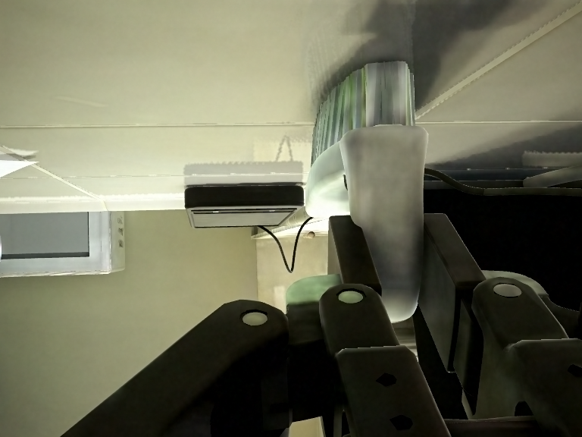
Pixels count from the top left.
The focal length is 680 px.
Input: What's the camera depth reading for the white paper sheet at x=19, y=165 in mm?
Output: 304
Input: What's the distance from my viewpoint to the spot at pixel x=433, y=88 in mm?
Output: 193
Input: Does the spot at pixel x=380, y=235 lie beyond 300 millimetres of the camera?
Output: No
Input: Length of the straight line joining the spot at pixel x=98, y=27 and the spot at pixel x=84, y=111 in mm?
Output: 81
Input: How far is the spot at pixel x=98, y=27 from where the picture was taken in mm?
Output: 132
